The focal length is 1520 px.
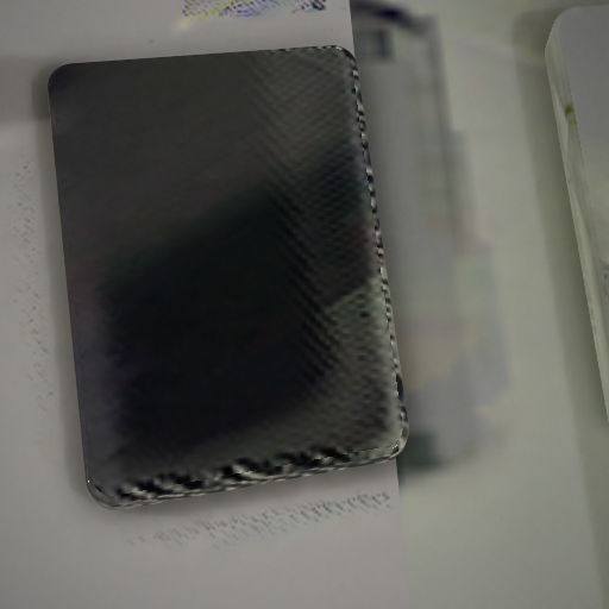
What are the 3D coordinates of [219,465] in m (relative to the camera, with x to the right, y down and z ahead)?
(-0.024, 0.046, 0.432)

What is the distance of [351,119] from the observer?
18.82 inches

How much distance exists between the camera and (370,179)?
47.0cm

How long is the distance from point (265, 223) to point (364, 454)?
0.079m

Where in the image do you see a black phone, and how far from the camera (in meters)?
(159,224), 0.461 meters

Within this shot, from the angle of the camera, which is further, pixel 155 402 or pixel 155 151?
pixel 155 151

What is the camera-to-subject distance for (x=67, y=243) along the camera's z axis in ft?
1.499

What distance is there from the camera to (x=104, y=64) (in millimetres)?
482

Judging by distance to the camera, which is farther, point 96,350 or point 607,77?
point 607,77

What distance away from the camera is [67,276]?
45.3 cm

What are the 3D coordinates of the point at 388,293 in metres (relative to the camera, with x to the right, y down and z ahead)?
(0.025, -0.003, 0.456)

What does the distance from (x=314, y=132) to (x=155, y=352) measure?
88 mm

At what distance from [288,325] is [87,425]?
0.066 metres

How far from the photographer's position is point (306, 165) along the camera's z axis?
47.1cm

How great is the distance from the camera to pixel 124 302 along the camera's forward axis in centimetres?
45.0

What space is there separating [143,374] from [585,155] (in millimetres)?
151

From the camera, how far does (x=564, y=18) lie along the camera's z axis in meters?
0.488
